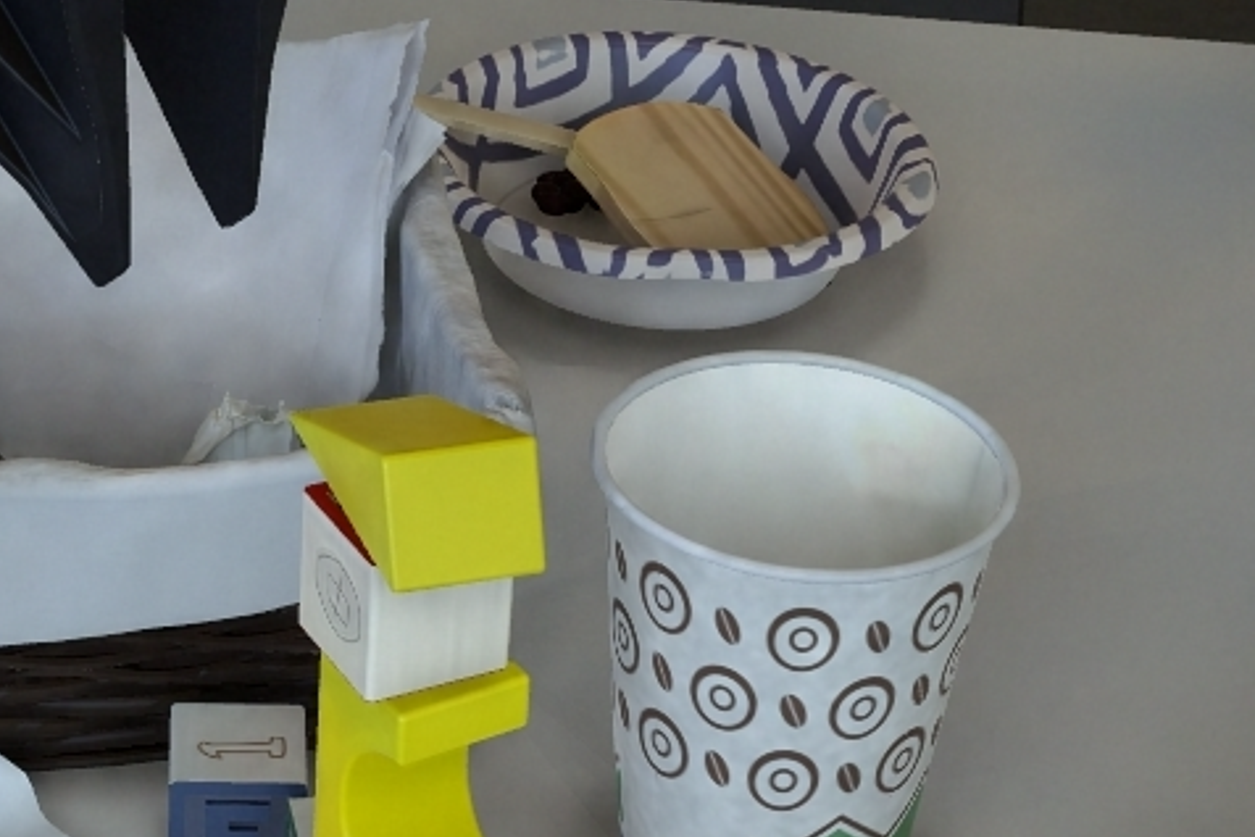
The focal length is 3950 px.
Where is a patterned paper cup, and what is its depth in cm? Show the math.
Pixel: (795, 480)
Edge pixels: (610, 609), (944, 713)
Size in the image = √((944 - 610)² + (713 - 609)²) = 350 px
Actual size ≈ 7.3 cm
Depth = focal length · actual size / size in the image = 3950 · 7.3 / 350 = 82.4 cm
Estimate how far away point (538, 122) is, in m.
1.136
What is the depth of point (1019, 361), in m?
1.092
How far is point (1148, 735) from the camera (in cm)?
93.8
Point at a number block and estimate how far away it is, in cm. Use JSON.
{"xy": [224, 817], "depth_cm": 86.4}
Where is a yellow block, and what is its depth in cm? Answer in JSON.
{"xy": [435, 480], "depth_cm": 70.3}
